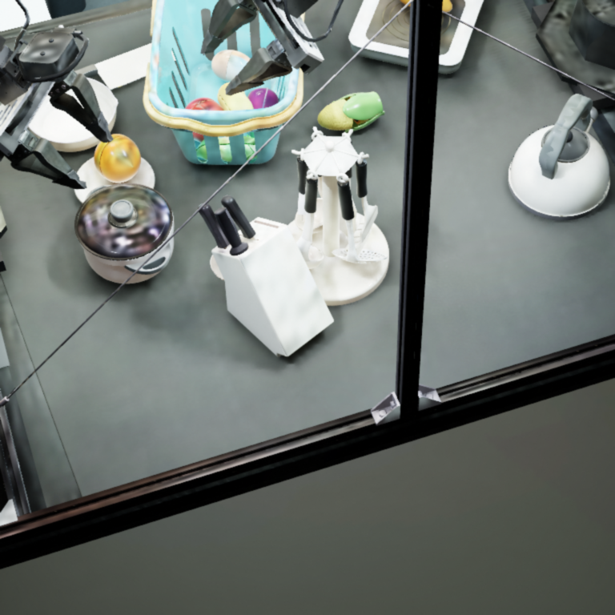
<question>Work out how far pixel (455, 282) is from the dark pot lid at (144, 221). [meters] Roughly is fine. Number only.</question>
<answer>0.4</answer>
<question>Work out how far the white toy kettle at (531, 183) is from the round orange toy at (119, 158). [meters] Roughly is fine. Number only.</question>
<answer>0.5</answer>
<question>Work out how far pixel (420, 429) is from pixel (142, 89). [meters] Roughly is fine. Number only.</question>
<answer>0.6</answer>
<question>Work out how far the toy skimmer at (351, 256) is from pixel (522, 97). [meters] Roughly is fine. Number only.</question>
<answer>0.4</answer>
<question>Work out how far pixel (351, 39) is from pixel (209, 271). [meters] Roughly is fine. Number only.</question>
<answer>0.4</answer>
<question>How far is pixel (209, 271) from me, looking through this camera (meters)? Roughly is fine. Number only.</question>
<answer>1.8</answer>
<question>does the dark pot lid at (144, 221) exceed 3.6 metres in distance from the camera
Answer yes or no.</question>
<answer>No.</answer>
